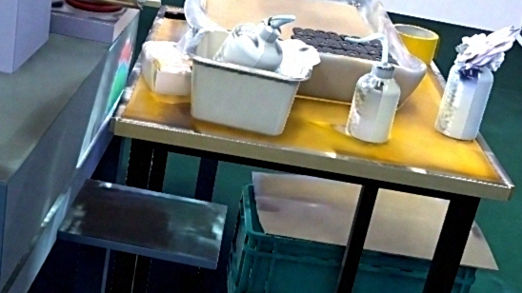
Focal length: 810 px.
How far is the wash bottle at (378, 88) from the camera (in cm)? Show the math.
Real size ≈ 6.0 cm
Opposite edges: (355, 89), (399, 88)
Size in the image = √((399 − 355)² + (89 − 88)²) = 44 px
Depth = focal length × real size ÷ size in the image = 810 × 6.0 ÷ 44 = 110.5 cm
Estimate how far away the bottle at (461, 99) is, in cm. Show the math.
Real size ≈ 6.1 cm
Opposite edges: (444, 94), (485, 106)
Size in the image = √((485 − 444)² + (106 − 94)²) = 43 px
Depth = focal length × real size ÷ size in the image = 810 × 6.1 ÷ 43 = 114.9 cm
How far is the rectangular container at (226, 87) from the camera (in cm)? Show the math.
Real size ≈ 14.1 cm
Opposite edges: (192, 66), (290, 108)
Size in the image = √((290 − 192)² + (108 − 66)²) = 107 px
Depth = focal length × real size ÷ size in the image = 810 × 14.1 ÷ 107 = 106.7 cm
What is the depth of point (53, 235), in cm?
91.1
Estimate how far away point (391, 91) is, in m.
1.109
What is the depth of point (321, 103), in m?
1.259
